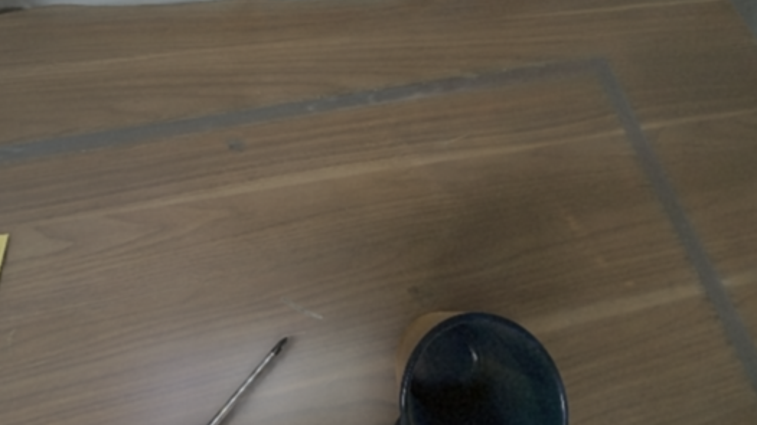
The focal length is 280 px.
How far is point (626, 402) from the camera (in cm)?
23.0
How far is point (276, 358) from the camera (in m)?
0.226
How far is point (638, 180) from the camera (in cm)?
29.0
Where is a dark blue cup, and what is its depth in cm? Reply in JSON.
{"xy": [479, 365], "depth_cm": 22.4}
